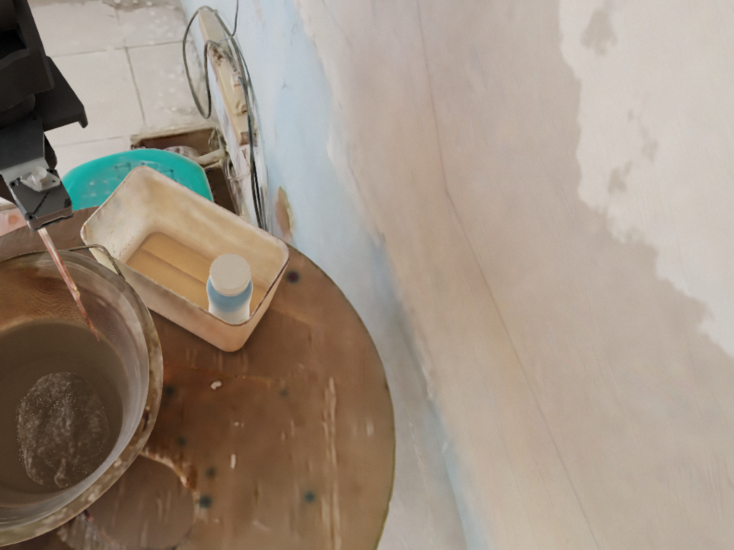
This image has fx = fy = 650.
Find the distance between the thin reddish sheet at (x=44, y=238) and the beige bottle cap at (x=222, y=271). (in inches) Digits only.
8.4
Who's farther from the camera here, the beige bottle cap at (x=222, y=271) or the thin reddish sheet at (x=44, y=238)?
beige bottle cap
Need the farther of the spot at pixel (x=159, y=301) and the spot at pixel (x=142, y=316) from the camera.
spot at pixel (x=159, y=301)
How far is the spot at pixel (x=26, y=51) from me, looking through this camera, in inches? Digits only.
14.6
